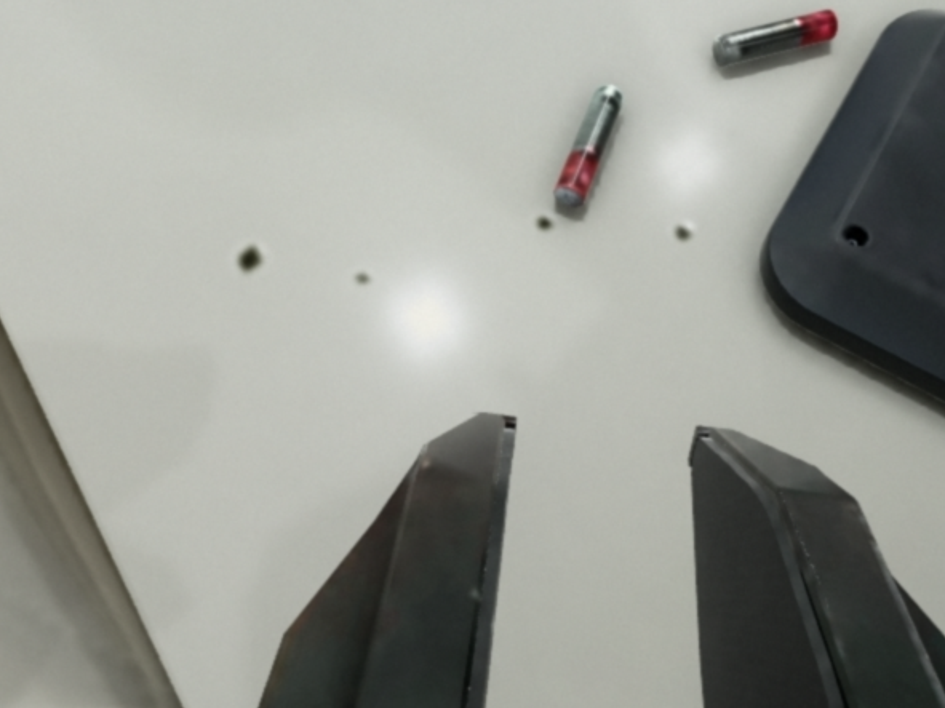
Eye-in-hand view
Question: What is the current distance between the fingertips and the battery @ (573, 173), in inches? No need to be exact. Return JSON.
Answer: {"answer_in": 7}

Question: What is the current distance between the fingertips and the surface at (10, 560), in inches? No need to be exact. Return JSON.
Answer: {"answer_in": 8}

